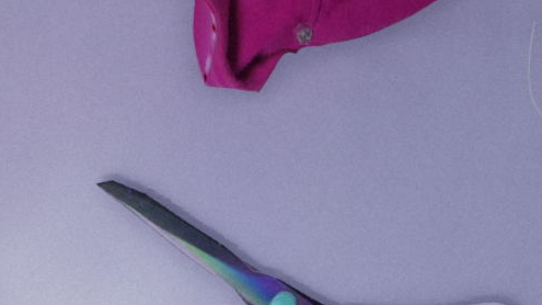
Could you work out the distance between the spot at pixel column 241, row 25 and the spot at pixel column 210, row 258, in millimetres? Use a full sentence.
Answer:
As the crow flies, the spot at pixel column 241, row 25 to the spot at pixel column 210, row 258 is 95 mm.
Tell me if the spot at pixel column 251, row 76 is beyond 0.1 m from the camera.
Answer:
yes
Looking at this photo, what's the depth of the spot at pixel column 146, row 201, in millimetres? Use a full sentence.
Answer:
The distance from the camera to the spot at pixel column 146, row 201 is 283 mm.
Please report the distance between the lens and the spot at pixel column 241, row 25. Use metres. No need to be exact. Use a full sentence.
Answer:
Relative to the camera, the spot at pixel column 241, row 25 sits at a depth of 0.27 m.
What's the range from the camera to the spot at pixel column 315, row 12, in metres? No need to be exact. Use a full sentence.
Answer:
From where the picture was taken, the spot at pixel column 315, row 12 is about 0.28 m away.
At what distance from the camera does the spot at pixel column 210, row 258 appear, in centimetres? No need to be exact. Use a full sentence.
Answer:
Looking through the camera, the spot at pixel column 210, row 258 is about 29 cm away.
